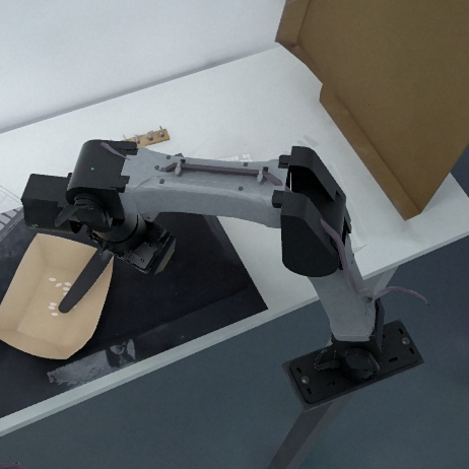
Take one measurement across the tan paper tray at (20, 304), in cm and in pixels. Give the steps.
Real size ≈ 19.2 cm
Edges: (30, 354), (81, 243)
Size in the image = sqrt((81 - 30)^2 + (354 - 243)^2) = 122 px
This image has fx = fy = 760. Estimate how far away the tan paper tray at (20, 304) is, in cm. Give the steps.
Distance from the camera = focal length * real size / size in the image = 760 * 19.2 / 122 = 119.6 cm
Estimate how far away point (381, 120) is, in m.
1.346
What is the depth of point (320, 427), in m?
1.415
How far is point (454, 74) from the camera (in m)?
1.145
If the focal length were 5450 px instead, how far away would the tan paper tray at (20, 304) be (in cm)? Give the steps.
Distance from the camera = focal length * real size / size in the image = 5450 * 19.2 / 122 = 857.7 cm
